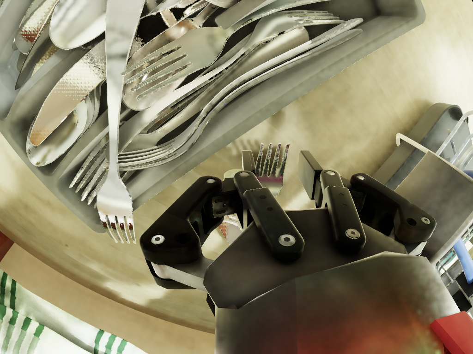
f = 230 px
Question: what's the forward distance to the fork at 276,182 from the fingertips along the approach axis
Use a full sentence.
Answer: The forward offset of the fork at 276,182 from the gripper's fingertips along the approach axis is 1.2 centimetres.

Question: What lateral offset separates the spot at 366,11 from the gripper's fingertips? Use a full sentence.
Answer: The arm's lateral step to align the jaws with the spot at 366,11 is 7.4 centimetres to the right.

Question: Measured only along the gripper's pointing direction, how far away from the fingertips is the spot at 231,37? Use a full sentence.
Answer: To be level with the spot at 231,37, the gripper must still advance 1.2 centimetres.

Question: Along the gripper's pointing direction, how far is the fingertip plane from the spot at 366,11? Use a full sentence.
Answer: For the fingertips to be even with the spot at 366,11, the arm must advance 1.9 centimetres.

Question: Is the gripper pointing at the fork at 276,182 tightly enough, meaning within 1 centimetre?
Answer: no

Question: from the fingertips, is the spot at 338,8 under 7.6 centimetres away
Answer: no

